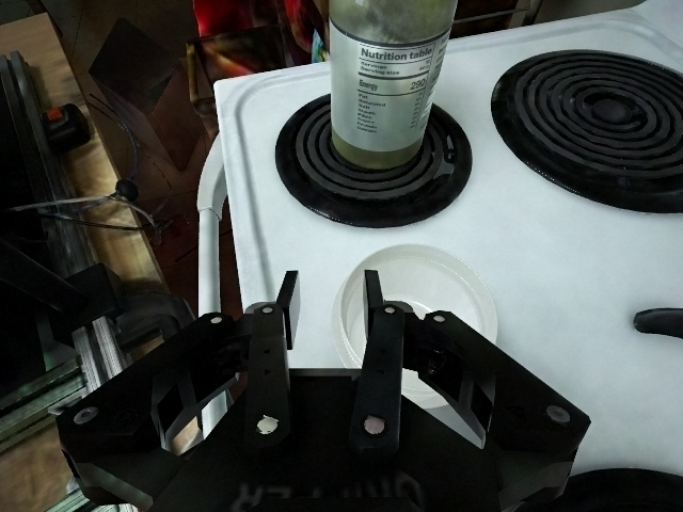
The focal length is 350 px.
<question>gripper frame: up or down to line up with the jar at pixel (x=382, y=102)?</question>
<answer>The gripper should go up.</answer>
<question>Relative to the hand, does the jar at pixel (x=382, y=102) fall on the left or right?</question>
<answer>Looks like right.</answer>
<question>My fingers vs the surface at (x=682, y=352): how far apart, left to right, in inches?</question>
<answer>My estimate is 9.5in to the right.</answer>
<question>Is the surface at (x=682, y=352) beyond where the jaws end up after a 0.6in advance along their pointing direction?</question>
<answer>yep</answer>
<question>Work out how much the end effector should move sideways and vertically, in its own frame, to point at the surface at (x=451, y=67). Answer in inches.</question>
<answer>You'd move 5.3in to the right and 5.1in up.</answer>
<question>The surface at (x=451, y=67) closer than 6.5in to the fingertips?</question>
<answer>nope</answer>
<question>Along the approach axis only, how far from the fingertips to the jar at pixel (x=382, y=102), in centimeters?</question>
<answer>Still 11.5cm.</answer>
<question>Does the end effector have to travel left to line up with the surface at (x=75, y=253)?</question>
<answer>yep</answer>
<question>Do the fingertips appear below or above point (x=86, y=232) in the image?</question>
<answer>The fingertips appear below point (x=86, y=232) in the image.</answer>
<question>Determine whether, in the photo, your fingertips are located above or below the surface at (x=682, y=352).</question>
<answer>In the photo, the fingertips are above the surface at (x=682, y=352).</answer>
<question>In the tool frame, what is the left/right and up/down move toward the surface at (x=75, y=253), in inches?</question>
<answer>Go 13.1in to the left and 3.3in down.</answer>
